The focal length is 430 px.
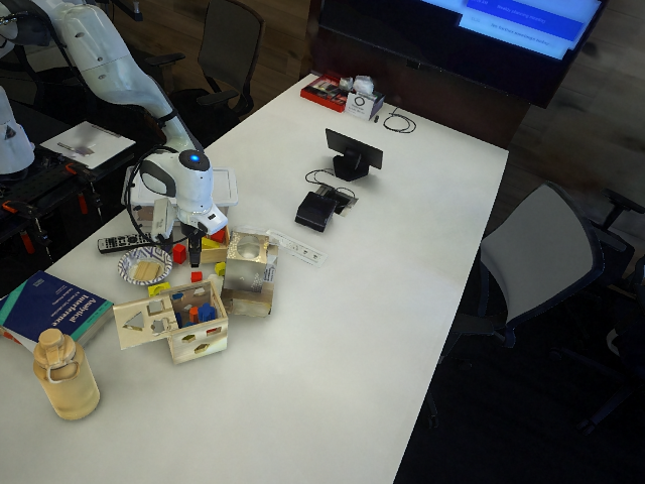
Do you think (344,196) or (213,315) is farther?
(344,196)

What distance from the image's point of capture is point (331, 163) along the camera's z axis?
1898mm

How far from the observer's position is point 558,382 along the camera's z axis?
220.8 centimetres

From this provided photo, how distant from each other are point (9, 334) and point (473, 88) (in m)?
2.181

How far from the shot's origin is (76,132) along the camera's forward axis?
58.02 inches

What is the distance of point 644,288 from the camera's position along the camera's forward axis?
6.195ft

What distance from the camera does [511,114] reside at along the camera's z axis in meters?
2.197

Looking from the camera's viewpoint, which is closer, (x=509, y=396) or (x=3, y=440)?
(x=3, y=440)

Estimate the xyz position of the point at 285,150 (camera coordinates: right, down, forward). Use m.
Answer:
(-0.164, -0.407, 1.905)

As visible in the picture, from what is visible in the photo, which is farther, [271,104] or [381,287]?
[271,104]

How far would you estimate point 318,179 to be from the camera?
1.796 metres

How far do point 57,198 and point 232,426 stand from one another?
2.712 ft

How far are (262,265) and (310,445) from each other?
471mm

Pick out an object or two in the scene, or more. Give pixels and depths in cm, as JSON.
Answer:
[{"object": "flat white board", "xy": [85, 136], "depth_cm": 146.7}, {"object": "box", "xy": [246, 276], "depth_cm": 121.2}, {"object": "chair", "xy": [521, 245], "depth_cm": 168.7}, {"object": "beige water bottle", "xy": [75, 398], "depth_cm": 91.5}, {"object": "wooden shape sorter cube", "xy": [202, 336], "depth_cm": 107.2}]

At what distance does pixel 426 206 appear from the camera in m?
1.805

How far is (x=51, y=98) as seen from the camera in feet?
7.558

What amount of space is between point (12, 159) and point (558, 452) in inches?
94.24

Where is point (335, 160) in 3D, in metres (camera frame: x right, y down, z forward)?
(0.056, -0.359, 1.892)
